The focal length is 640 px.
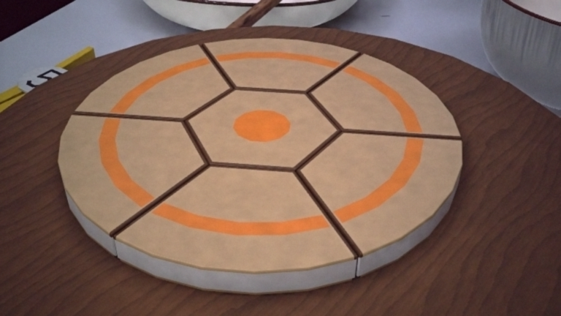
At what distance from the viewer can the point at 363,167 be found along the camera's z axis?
0.187 metres

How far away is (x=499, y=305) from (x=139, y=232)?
9.2 cm

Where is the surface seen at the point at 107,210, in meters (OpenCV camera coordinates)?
(-0.046, 0.014, 0.171)

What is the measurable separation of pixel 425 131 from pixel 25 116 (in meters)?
0.137

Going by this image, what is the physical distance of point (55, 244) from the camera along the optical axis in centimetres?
17.3

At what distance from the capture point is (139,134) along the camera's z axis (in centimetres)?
20.0

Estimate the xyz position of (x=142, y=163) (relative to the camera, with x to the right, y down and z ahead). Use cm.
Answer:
(-4.1, 0.2, 18.8)

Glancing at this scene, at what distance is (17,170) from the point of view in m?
0.199

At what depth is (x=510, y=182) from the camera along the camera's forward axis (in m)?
0.196

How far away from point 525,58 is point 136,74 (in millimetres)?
182

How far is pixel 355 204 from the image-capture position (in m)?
0.174

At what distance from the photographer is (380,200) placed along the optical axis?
17.5 centimetres

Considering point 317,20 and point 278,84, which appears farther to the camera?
point 317,20

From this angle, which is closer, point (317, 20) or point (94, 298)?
point (94, 298)

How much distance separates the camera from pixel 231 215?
0.557ft

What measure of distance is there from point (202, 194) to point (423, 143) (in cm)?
7.0

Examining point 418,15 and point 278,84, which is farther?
point 418,15
